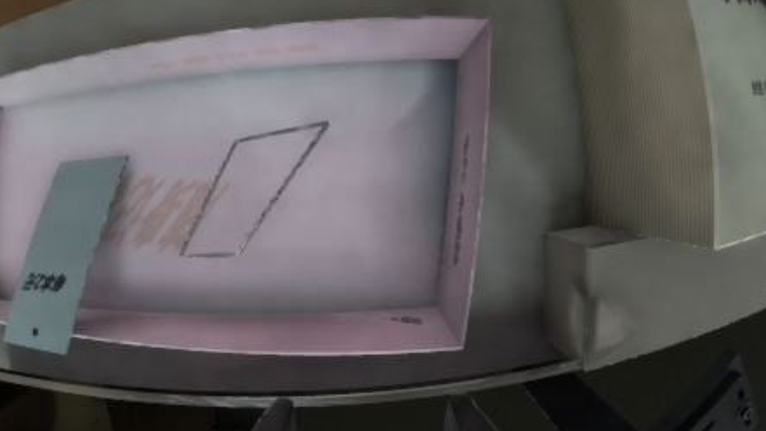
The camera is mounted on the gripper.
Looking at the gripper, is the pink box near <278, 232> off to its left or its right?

Left.

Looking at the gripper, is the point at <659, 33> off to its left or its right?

Right.

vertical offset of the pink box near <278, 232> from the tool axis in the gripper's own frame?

0.045 m down.

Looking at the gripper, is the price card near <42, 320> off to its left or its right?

Left.

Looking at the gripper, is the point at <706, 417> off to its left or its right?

Right.

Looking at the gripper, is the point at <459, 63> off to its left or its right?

Right.

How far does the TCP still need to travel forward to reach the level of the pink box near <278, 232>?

0.169 m.

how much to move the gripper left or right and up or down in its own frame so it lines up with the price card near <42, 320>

0.197 m left / 0.077 m down.

